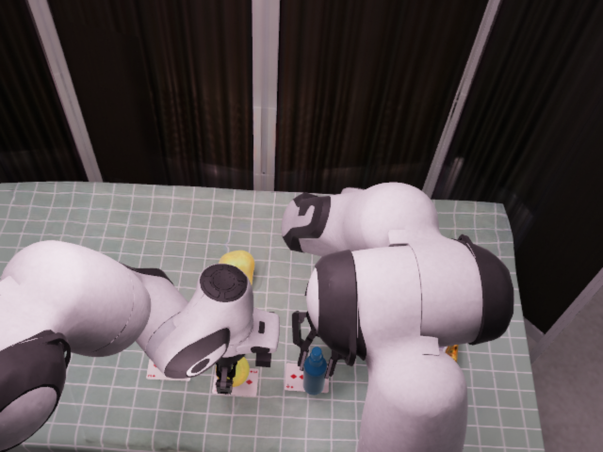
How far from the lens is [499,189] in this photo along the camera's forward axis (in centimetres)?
163.0

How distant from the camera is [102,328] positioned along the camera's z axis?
2.130ft

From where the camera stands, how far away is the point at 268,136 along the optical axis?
1.499 m

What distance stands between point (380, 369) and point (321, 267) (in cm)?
11.8

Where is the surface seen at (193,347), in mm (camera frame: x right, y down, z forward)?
(-152, 170, 894)

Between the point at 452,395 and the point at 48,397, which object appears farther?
the point at 452,395

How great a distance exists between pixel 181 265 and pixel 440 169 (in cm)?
78.1

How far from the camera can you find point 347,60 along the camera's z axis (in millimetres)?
1371

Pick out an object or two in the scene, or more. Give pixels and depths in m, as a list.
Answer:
- blue bottle [312,379]: 1.155 m

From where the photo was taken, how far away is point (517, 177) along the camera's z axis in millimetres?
1560

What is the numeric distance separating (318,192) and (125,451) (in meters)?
0.848

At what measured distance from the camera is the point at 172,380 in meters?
1.244

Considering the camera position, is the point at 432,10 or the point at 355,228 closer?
the point at 355,228

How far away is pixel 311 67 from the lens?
4.466 ft

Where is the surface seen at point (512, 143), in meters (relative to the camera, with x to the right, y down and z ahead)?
(0.501, -0.196, 1.513)

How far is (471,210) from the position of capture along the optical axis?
1525mm

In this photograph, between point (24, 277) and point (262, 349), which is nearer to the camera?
point (24, 277)

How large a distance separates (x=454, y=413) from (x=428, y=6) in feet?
3.101
